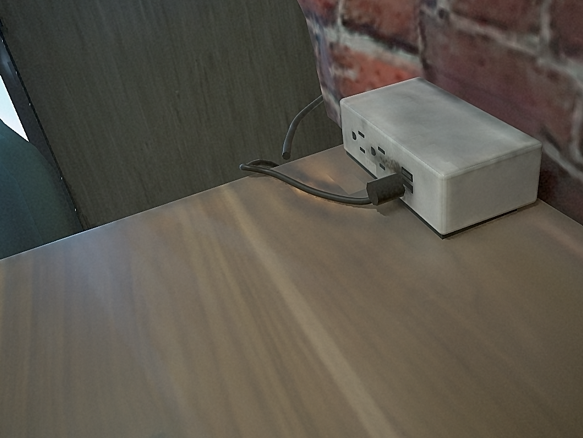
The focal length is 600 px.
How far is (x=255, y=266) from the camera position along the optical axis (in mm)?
378

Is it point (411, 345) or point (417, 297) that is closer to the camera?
point (411, 345)

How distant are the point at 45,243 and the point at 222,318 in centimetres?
149.4

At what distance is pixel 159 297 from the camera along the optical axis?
0.37 meters

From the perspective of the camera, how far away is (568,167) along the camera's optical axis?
1.191ft

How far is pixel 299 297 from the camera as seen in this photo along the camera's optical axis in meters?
0.35

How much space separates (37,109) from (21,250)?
1.272ft

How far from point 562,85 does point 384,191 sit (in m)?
0.12

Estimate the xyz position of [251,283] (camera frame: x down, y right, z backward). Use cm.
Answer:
(3.9, -2.4, -36.4)

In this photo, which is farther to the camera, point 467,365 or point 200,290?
point 200,290

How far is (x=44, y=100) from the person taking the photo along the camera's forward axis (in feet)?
5.07

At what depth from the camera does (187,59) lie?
1641 millimetres

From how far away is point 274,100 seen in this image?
1.80 metres

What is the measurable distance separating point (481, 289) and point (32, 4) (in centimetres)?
143.1

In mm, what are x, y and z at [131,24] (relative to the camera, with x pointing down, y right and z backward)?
(-500, -412, -1543)

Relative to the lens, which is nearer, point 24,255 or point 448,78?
point 24,255

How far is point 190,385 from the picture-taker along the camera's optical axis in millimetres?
305

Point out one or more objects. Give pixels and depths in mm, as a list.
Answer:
- white power socket box (490, 159): 351 mm
